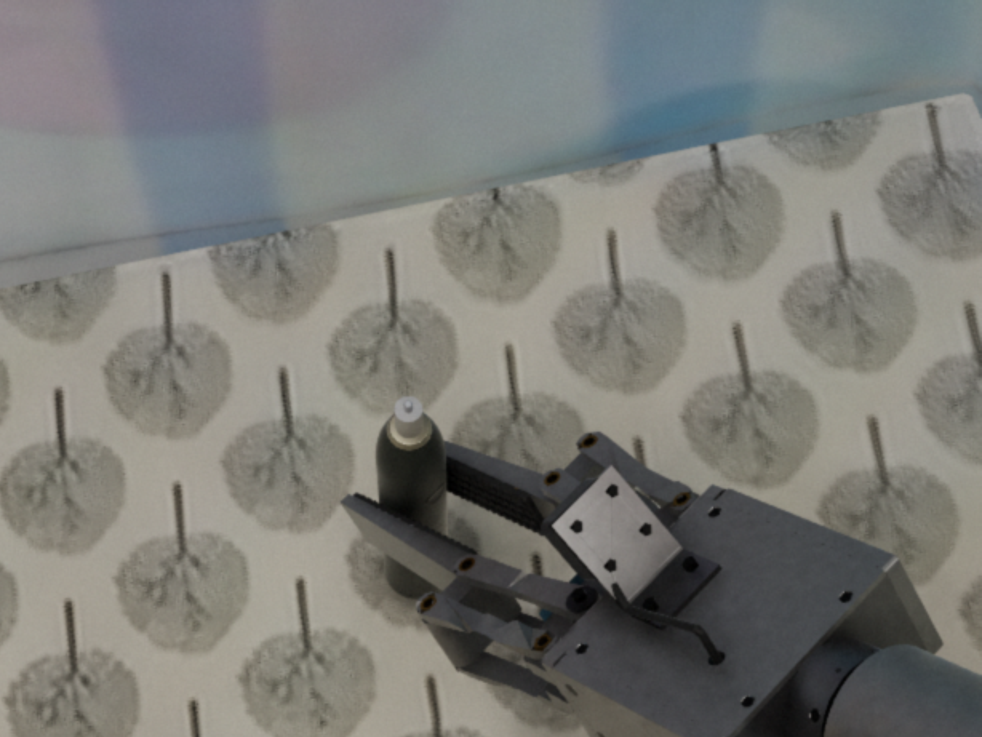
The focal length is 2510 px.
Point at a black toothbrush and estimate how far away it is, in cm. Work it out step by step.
Position in the image: (415, 450)
Opposite edges: (376, 467), (446, 465)
Apparent size = √((446 - 376)² + (467 - 465)²) = 70 px
Actual size ≈ 2.4 cm
Distance from the camera = focal length × actual size / apparent size = 2510 × 2.4 / 70 = 86.1 cm
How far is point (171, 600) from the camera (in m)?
0.964
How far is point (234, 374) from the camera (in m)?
1.000
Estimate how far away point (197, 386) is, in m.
0.999
